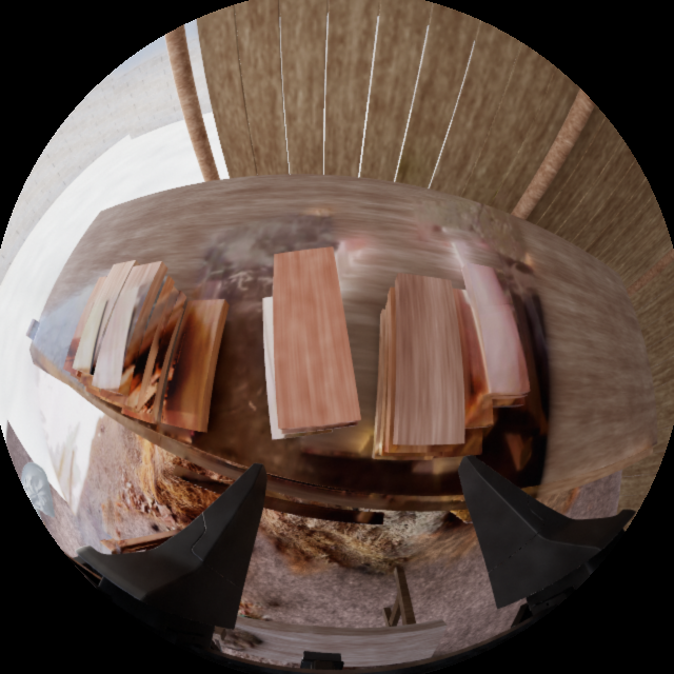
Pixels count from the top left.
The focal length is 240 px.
Is point (220, 502) more remote from the camera than the orange-brown plank at pixel (187, 358)?
no

Is point (291, 333) more remote from the camera than point (127, 269)?
no

Is point (319, 398) more remote from the camera than the reddish plank at pixel (300, 288)?
no

how far is the orange-brown plank at pixel (187, 358) from the reddish plank at pixel (300, 288) in real life
[m]
0.202m

Point (324, 411): more than 0.4m from the lens or not?
no

